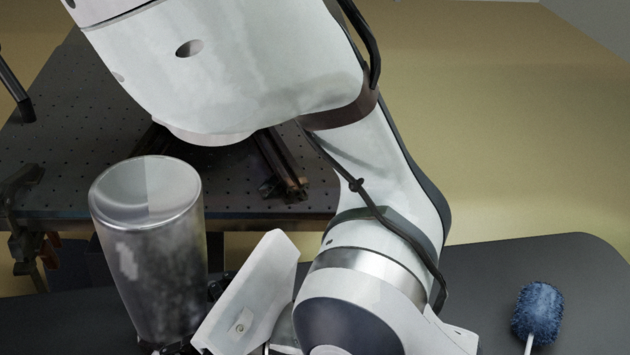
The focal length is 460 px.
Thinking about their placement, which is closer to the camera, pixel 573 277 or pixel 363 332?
pixel 363 332

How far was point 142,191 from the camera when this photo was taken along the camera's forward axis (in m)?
0.40

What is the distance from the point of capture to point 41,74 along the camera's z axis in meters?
0.88

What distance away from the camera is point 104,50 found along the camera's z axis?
0.671 ft

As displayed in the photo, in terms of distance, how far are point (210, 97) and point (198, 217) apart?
0.745 feet

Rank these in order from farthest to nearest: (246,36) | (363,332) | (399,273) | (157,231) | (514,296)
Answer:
(514,296) > (157,231) > (399,273) > (363,332) > (246,36)

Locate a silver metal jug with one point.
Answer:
(130, 200)

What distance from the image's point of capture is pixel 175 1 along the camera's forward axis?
0.591 ft

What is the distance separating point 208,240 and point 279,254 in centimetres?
49.8

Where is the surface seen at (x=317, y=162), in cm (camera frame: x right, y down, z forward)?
(0.4, -2.5, 78.7)

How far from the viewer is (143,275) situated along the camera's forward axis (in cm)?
40.8

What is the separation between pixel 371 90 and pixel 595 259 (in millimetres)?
629

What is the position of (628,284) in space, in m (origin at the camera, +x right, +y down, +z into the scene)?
(0.489, 0.166, 0.719)

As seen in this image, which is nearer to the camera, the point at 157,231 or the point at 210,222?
the point at 157,231

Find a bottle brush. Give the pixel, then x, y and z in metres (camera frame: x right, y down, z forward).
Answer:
[533,322], at (0.279, 0.185, 0.591)

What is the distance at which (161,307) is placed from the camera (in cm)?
44.7

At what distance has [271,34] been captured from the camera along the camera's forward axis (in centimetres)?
20.1

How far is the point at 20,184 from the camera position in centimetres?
62.4
